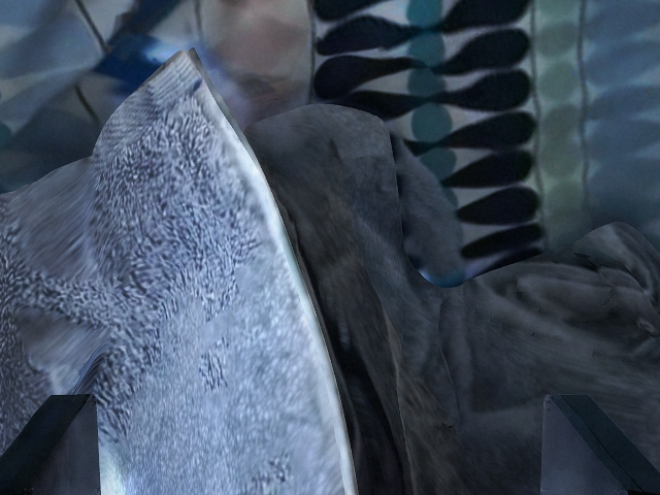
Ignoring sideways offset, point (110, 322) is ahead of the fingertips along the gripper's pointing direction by 17.1 centimetres.
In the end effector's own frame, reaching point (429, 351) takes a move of 4.9 centimetres right, 5.6 centimetres down and 22.4 centimetres forward.
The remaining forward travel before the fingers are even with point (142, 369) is 17.0 centimetres.
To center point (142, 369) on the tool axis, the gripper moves 6.3 centimetres left and 4.6 centimetres down.
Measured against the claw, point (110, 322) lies left.
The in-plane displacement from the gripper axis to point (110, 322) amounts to 7.5 centimetres left and 2.9 centimetres down.
